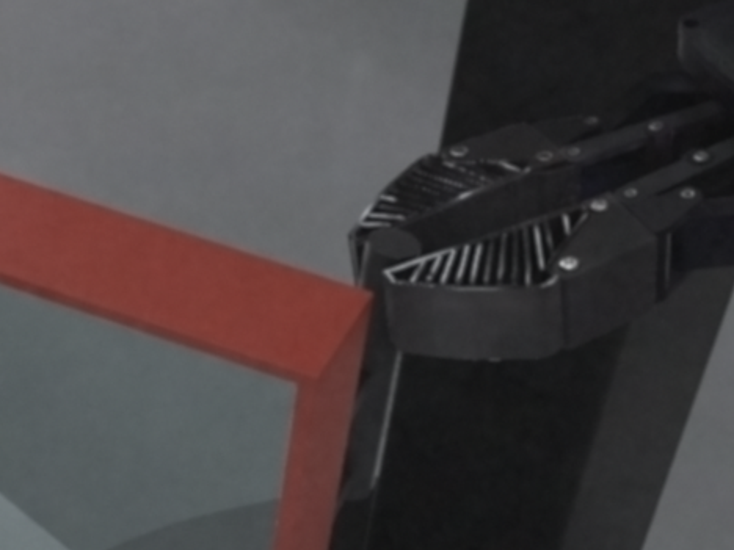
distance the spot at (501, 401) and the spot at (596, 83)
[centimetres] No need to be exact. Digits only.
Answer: 23
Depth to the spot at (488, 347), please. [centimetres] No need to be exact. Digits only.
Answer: 40
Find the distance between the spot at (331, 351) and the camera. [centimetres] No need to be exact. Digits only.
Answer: 36
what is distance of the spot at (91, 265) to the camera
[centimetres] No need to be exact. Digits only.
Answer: 37
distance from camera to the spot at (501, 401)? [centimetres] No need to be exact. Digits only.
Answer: 90
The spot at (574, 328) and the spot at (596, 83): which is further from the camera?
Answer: spot at (596, 83)
